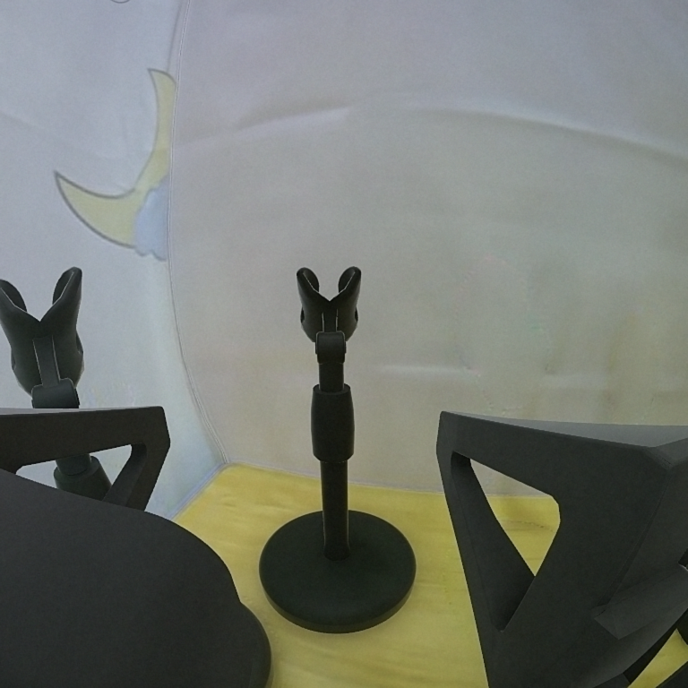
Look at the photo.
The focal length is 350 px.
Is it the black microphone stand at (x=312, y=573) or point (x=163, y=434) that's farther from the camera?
The black microphone stand at (x=312, y=573)
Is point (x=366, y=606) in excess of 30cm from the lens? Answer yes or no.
No
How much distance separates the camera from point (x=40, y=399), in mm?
~79mm
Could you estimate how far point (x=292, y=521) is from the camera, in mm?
~240mm
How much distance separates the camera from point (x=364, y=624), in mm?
~160mm
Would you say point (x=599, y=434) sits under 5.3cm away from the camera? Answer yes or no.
Yes
